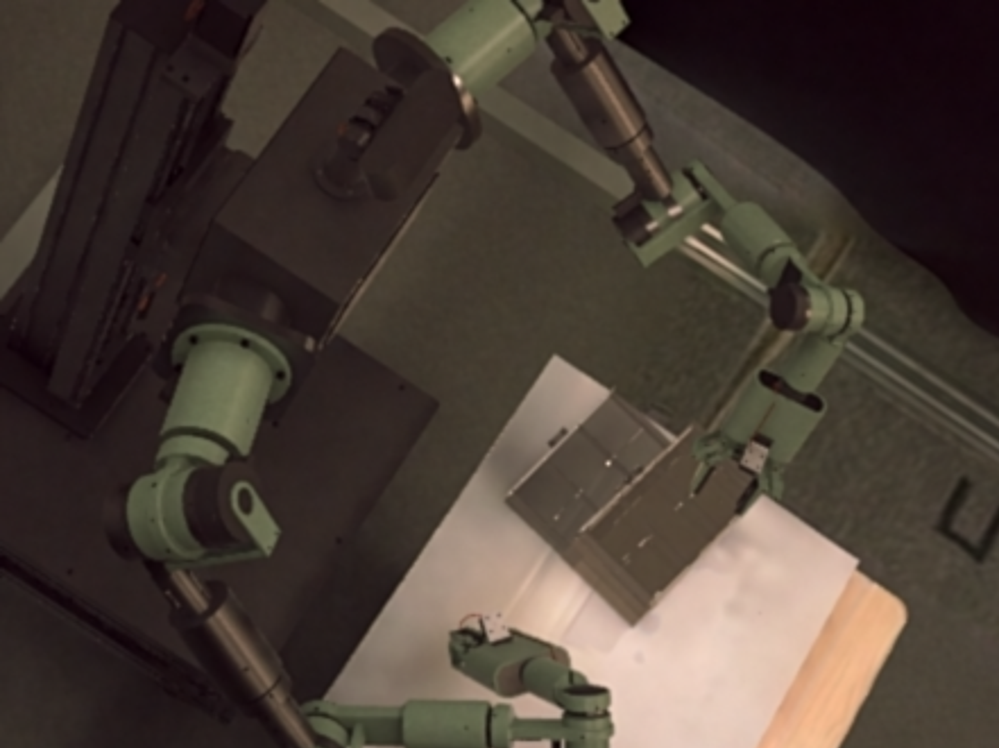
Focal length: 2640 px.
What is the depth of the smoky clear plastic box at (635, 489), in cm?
344.2
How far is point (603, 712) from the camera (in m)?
2.938
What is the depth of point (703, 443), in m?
3.351
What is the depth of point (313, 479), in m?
3.637
